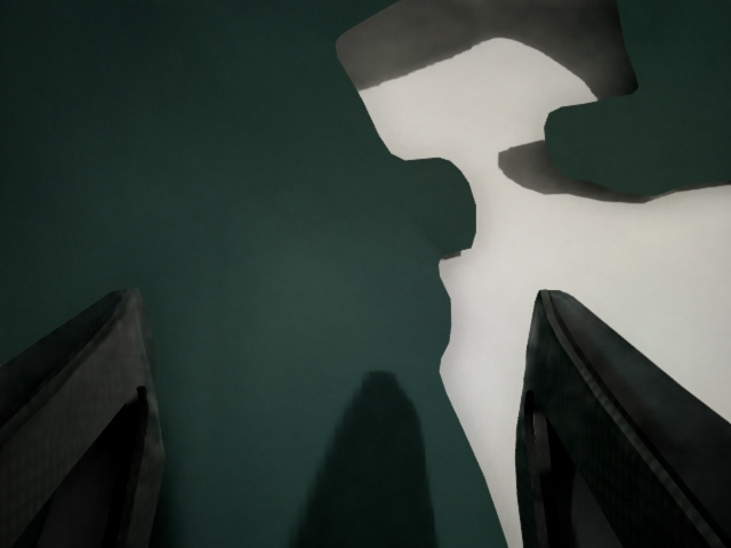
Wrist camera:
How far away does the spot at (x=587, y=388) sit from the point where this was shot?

Roughly 2.8 inches

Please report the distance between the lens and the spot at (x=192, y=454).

Roughly 5.0 inches

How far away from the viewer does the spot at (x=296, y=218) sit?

Roughly 5.7 inches

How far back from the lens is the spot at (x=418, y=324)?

Roughly 5.8 inches

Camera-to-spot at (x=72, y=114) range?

Roughly 5.6 inches

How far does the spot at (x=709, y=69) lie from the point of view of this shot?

Roughly 6.5 inches

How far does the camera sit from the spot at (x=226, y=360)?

Roughly 5.2 inches

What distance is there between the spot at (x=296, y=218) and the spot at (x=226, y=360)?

Roughly 1.1 inches

